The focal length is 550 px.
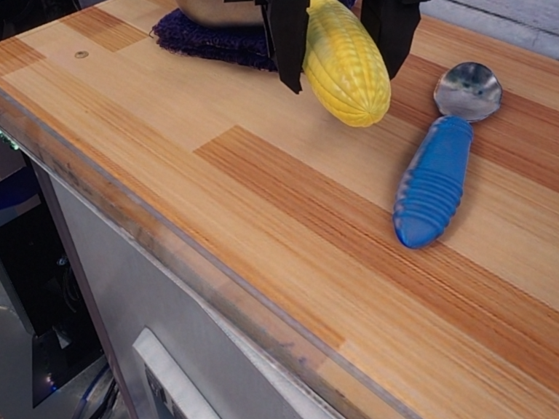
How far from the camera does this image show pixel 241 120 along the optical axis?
0.906ft

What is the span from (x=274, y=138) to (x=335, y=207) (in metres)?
0.05

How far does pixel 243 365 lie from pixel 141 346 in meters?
0.12

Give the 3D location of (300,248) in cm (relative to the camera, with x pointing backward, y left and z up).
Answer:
(-21.7, -0.8, -1.5)

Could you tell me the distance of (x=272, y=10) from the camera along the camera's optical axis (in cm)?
20.4

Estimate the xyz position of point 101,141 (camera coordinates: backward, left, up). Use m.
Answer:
(-0.263, 0.087, 0.033)

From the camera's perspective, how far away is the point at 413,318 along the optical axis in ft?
0.64

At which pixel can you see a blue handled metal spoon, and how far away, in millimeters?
[422, 207], 217 millimeters

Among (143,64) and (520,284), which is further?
(143,64)

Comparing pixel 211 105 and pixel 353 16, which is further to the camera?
pixel 211 105

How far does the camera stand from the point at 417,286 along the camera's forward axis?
0.20 m

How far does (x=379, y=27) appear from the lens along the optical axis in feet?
0.72

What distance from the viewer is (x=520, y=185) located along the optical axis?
0.801 feet

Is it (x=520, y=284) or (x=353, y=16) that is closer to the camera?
(x=520, y=284)

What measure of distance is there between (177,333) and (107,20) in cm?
21.6

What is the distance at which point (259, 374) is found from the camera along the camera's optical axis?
0.631 feet

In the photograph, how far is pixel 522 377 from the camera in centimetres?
18.0

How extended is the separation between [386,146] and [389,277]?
0.08m
